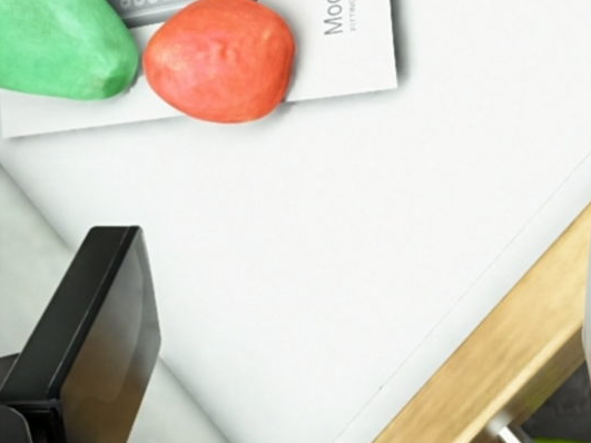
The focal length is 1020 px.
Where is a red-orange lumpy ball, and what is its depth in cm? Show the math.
Position in the image: (204, 61)
Edges: (160, 27), (285, 90)
Size in pixels = sqrt((285 - 160)^2 + (90 - 27)^2) = 140 px
True size: about 5.3 cm
Distance = focal length * true size / size in pixels = 1020 * 5.3 / 140 = 38.6 cm
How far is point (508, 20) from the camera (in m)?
0.38
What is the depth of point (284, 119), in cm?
42.2
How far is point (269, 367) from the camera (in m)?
0.44
